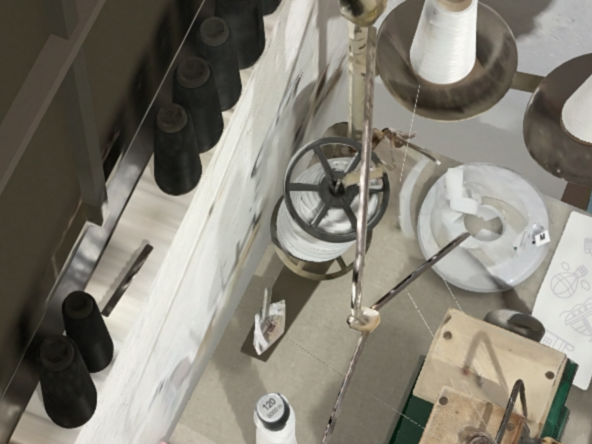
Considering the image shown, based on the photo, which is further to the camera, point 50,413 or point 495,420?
point 495,420

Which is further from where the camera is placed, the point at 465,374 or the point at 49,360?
the point at 465,374

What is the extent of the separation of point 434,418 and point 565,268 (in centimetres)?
37.9

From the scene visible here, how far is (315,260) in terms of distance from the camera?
72.47 inches

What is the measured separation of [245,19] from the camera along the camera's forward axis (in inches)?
57.79

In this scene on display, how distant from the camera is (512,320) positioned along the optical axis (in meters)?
1.78

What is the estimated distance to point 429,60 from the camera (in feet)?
5.20

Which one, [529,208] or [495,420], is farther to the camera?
[529,208]

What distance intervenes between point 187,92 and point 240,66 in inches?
5.47

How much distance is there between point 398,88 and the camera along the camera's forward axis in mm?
1640

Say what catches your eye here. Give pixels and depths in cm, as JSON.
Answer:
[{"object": "white round disc", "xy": [476, 187], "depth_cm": 195.8}, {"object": "black thread cone", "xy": [179, 149], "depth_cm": 140.6}, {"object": "large white spool", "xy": [312, 238], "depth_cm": 174.3}, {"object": "thread stand", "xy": [550, 135], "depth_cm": 163.0}]

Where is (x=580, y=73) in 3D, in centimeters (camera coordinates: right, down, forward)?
(29.6, -15.5, 164.4)

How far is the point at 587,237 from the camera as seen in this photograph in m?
1.95

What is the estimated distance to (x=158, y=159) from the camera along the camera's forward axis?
142.9 cm

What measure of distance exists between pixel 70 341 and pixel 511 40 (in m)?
0.61

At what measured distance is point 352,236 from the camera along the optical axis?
170.6 centimetres

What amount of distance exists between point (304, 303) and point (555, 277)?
313 millimetres

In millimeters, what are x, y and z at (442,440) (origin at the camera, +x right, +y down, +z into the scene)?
(149, 223, 1609)
